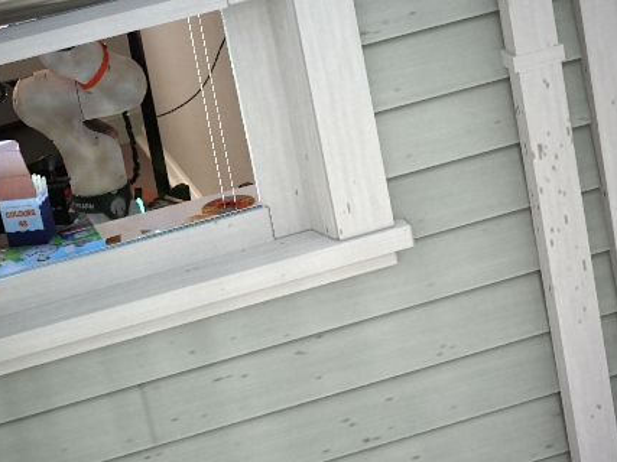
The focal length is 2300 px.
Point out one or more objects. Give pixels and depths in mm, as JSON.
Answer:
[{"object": "black clamp", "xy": [55, 186], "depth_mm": 3923}]

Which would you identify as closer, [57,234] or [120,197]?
[57,234]

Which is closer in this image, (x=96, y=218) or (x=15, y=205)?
(x=15, y=205)

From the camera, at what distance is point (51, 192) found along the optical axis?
12.866ft

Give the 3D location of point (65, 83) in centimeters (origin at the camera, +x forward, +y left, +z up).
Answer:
(436.4, 46.0, 28.1)

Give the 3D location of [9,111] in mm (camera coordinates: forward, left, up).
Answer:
(4872, 633, 252)

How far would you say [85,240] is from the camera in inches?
151.53

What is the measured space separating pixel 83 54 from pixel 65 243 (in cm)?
53.8

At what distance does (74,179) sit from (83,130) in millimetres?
97

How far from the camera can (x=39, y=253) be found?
12.566ft

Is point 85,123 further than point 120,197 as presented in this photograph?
Yes

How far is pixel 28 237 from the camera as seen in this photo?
386.9 centimetres

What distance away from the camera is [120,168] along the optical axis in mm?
4447

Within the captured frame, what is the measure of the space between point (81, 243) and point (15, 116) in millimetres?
1055

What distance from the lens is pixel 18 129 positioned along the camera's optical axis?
4.80m

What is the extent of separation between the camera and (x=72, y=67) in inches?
168.31

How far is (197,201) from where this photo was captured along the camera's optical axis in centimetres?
413.2

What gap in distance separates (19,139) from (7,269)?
3.281 feet
